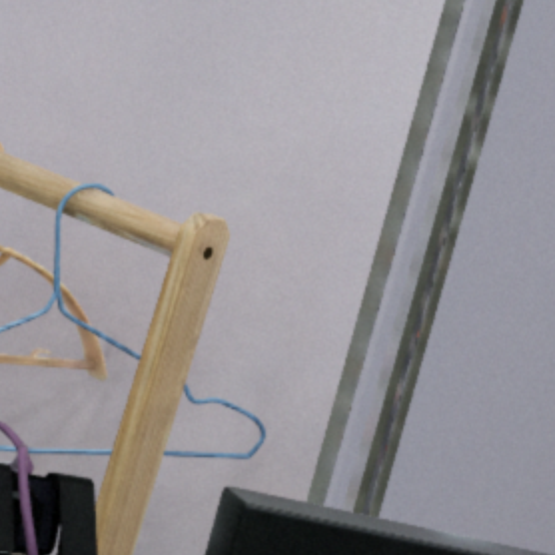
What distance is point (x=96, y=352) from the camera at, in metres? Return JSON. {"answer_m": 3.4}
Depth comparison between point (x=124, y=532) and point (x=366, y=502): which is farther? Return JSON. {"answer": "point (x=124, y=532)"}
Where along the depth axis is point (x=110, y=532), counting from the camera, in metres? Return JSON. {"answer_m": 3.1}
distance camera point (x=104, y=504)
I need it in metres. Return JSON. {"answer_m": 3.0}
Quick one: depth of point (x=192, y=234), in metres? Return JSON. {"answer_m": 3.0}
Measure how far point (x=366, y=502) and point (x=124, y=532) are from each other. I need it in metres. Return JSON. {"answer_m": 1.0}
